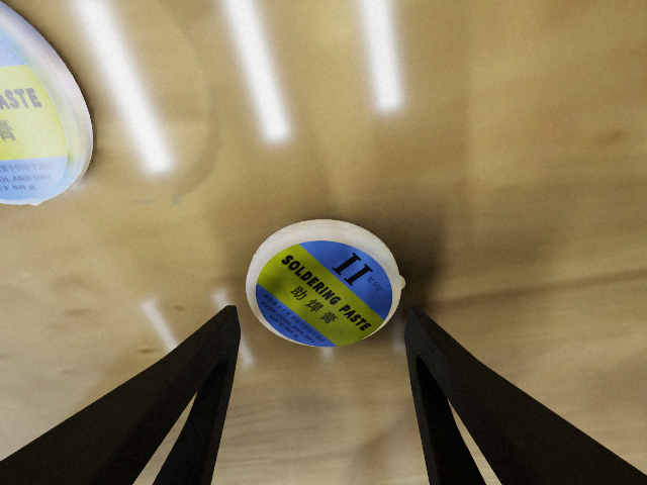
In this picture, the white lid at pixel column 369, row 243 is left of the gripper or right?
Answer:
right
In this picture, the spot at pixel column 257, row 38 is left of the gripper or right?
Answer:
left
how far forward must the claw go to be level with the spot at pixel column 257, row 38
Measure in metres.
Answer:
around 0.014 m
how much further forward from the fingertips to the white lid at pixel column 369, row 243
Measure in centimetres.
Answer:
around 0.7 cm
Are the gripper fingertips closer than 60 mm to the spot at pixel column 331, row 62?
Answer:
no
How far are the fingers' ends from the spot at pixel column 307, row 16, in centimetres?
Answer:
around 8.7 cm
